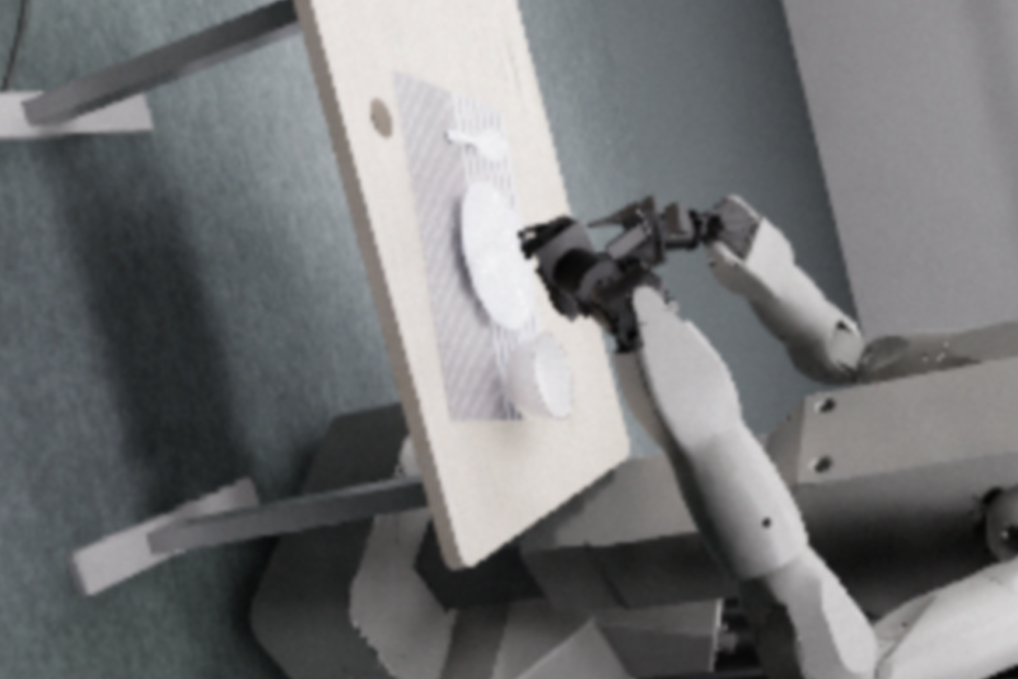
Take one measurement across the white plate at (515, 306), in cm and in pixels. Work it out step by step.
True size ≈ 20.3 cm
Edge pixels: (474, 182), (518, 328)
Apparent size = sqrt((518 - 474)^2 + (328 - 182)^2) = 152 px
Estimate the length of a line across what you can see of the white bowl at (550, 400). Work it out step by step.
True size ≈ 11.3 cm
Edge pixels: (536, 332), (536, 420)
Apparent size = 420 - 332 = 88 px
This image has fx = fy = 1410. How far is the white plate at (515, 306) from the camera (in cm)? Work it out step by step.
Distance = focal length * true size / apparent size = 1410 * 20.3 / 152 = 188.3 cm
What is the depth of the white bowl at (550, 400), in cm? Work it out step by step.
Distance = focal length * true size / apparent size = 1410 * 11.3 / 88 = 181.1 cm
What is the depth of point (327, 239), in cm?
272.5
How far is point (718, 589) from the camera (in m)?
2.115
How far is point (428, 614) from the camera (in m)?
2.314
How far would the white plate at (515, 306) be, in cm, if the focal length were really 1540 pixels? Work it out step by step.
Distance = focal length * true size / apparent size = 1540 * 20.3 / 152 = 205.7 cm
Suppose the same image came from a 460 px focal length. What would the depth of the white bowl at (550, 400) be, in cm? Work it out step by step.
Distance = focal length * true size / apparent size = 460 * 11.3 / 88 = 59.1 cm
